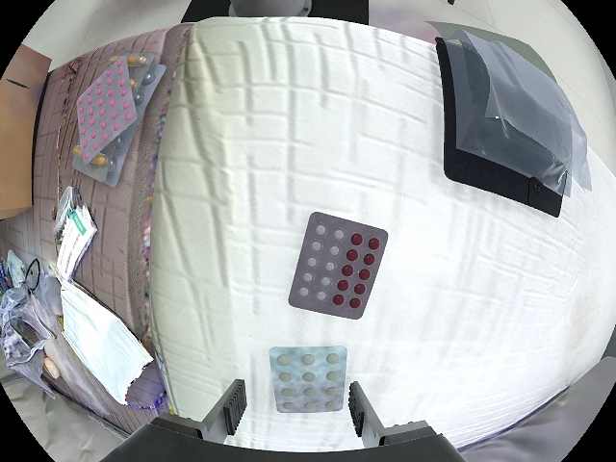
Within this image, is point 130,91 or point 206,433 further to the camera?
point 130,91

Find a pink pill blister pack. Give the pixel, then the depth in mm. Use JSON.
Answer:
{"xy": [104, 96], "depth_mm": 109}

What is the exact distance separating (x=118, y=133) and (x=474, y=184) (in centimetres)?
23.9

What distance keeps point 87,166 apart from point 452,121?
0.27 meters

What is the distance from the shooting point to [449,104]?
12.2 cm

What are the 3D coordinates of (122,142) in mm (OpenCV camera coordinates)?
(-135, -64, 126)

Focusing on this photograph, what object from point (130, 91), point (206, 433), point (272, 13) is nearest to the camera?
point (206, 433)

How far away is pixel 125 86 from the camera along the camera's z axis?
0.11 meters

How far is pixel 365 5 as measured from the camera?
0.41 meters

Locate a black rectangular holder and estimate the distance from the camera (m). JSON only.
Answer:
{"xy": [500, 137], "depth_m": 0.102}

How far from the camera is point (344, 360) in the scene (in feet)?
0.51

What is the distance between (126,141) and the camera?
128mm

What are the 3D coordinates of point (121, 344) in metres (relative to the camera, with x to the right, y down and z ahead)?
(-0.162, 0.099, 0.144)

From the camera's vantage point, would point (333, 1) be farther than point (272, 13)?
Yes

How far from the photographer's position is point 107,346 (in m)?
0.14

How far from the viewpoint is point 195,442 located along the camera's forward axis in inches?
2.43

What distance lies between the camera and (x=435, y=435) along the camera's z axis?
6.4 centimetres

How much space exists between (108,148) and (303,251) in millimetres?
163

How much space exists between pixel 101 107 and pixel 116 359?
0.692 ft
